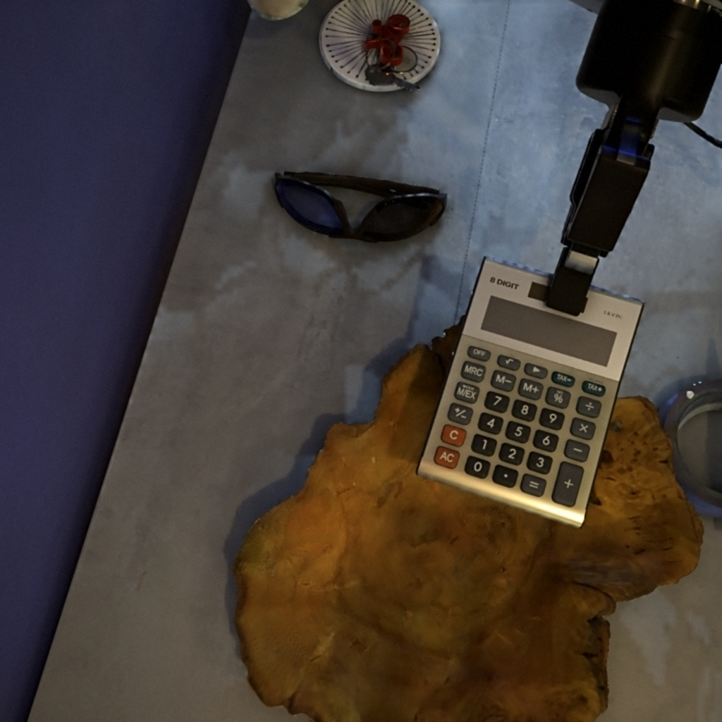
**Question:** depth of the black sunglasses at pixel (327, 210)
**Answer:** Estimated at 63.5 cm.

**Question:** the depth at the calculator at pixel (510, 354)?
**Answer:** 51.3 cm, roughly.

**Question:** Estimate how far from the lens the surface at (647, 674) is.
**Answer:** Its depth is about 54.6 cm.

**Question:** Depth reading at the surface at (6, 639)?
**Answer:** It's 50.5 cm away.

**Question:** When you look at this photo, can you tell me which of the two, the surface at (51, 468) or the surface at (411, 124), is positioned farther away from the camera that took it?
**Answer:** The more distant is the surface at (411, 124).

**Question:** Give me the depth of the surface at (273, 694).
**Answer:** About 49.4 cm.

**Question:** in the picture how much farther away the surface at (350, 3) is than the surface at (526, 481)
**Answer:** My estimate is 24.5 cm.

